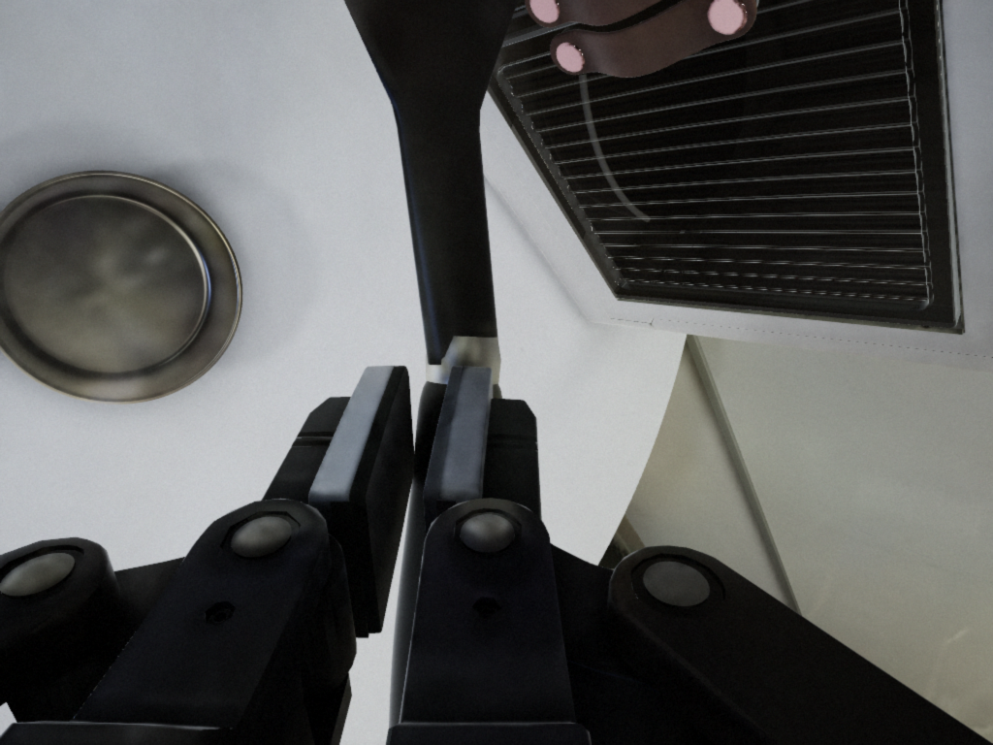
| the metal bowl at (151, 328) offset from gripper (L/R) | left 14.7 cm |
